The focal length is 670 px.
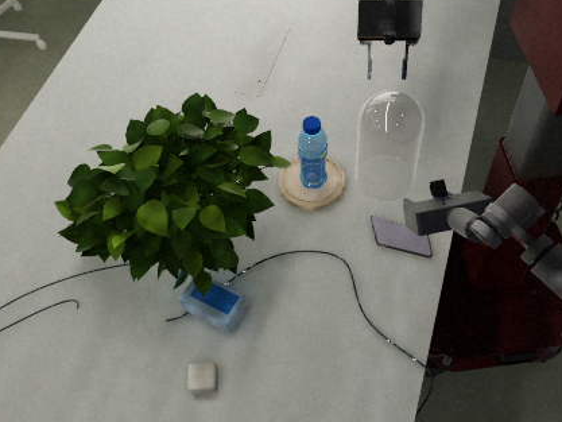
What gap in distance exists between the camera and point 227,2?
209.7cm

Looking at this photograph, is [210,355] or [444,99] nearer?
[210,355]

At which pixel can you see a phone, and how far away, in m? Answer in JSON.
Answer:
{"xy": [400, 242], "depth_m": 1.549}

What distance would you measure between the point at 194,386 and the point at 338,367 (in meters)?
0.30

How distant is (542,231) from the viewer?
1.70 m

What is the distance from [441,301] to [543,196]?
502 millimetres

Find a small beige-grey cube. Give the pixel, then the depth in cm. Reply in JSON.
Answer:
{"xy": [200, 372], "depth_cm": 136.8}

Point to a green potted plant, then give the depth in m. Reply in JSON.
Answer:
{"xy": [142, 192], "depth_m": 1.281}

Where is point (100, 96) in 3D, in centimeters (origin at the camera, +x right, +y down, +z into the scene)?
(-51.6, -32.7, 189.4)

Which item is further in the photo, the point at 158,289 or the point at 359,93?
the point at 359,93

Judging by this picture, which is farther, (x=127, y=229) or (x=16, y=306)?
(x=16, y=306)

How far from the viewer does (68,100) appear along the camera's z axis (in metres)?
1.89

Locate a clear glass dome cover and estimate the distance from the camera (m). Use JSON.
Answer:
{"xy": [392, 162], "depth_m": 1.502}

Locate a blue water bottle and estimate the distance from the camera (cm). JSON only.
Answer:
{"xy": [314, 169], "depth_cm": 157.2}

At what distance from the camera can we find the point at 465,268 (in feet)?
6.52

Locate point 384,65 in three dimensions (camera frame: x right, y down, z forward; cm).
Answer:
(29.3, -41.1, 189.4)

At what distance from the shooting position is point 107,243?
4.364 feet

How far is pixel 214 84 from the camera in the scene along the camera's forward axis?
1.89 m

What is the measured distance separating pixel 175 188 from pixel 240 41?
2.559 feet

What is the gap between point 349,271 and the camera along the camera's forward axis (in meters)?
1.52

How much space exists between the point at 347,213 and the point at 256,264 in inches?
10.08

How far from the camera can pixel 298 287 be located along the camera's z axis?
59.33 inches
